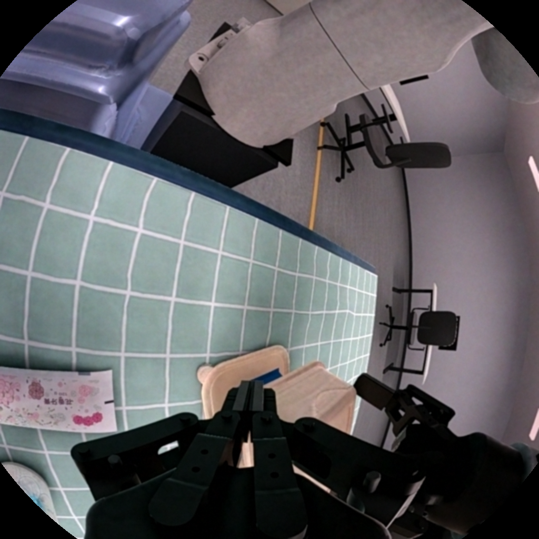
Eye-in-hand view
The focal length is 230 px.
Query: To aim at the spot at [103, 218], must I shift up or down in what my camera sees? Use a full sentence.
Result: To face the spot at [103, 218] head-on, the arm should shift in its camera frame up.
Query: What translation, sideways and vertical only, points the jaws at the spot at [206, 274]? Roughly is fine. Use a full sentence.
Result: The lateral and vertical move bringing the gripper in line with the spot at [206, 274] is 5 centimeters to the left and 8 centimeters up.
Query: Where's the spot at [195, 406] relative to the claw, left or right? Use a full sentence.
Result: To center on the spot at [195, 406], the arm must translate left.
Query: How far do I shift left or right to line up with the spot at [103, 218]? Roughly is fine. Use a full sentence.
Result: The sideways correction needed to align the end effector with the spot at [103, 218] is 11 centimeters to the left.
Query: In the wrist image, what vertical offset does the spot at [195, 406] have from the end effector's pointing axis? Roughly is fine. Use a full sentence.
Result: Relative to where the jaws point in the wrist view, the spot at [195, 406] is 5 centimeters down.
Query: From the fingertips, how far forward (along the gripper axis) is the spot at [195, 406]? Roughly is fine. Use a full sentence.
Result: In the pointing direction, the distance still to close between the jaws and the spot at [195, 406] is 6 centimeters.
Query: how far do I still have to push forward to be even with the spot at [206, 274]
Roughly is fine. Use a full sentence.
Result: Counting only the direction the gripper points, the spot at [206, 274] is ahead of the jaw tips by 7 centimeters.
